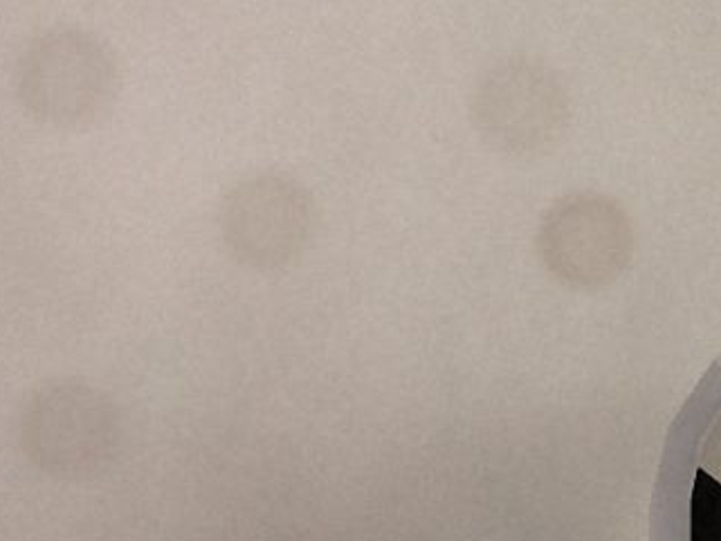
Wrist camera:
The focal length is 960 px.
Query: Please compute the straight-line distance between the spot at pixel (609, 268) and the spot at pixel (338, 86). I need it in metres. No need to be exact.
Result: 0.02 m.
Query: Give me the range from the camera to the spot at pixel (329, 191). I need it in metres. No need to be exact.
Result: 0.06 m.
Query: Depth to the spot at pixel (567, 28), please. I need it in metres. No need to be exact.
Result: 0.06 m.
